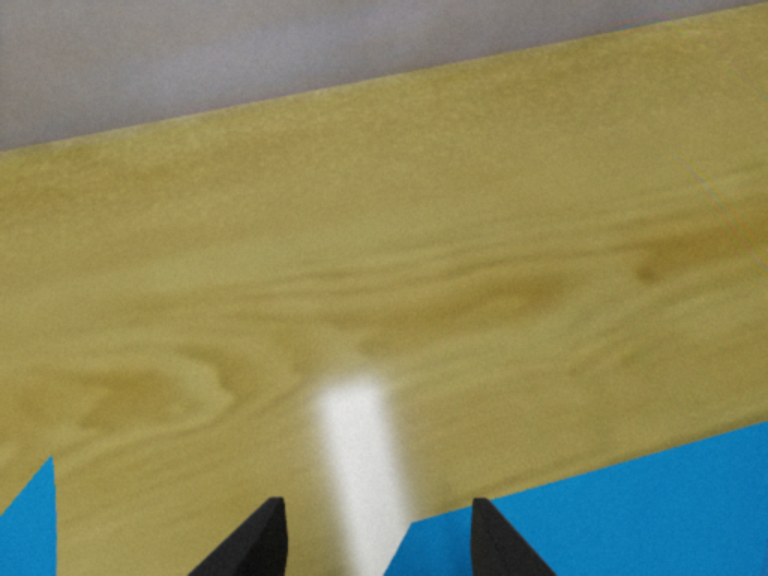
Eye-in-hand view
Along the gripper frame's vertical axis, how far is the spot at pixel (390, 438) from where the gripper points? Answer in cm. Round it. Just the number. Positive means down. 6
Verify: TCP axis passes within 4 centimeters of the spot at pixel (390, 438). No.
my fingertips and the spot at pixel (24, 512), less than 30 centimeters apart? Yes.
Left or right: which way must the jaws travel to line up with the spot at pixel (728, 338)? right
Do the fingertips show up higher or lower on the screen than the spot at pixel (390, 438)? Lower.
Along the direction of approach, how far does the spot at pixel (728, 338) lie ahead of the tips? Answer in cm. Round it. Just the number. 14
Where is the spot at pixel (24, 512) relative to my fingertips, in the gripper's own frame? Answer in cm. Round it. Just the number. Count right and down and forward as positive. -16, 8, 9
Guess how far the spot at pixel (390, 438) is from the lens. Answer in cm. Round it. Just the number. 23
